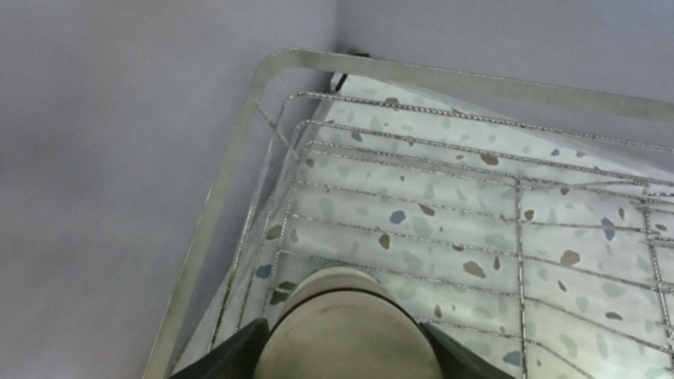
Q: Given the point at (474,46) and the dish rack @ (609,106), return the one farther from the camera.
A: The point at (474,46)
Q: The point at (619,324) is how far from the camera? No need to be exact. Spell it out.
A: Twenty centimetres
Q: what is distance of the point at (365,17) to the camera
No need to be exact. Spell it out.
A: Twenty-four centimetres
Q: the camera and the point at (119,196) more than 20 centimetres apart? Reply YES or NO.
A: NO
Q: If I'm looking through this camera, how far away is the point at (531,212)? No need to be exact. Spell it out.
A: Twenty-three centimetres
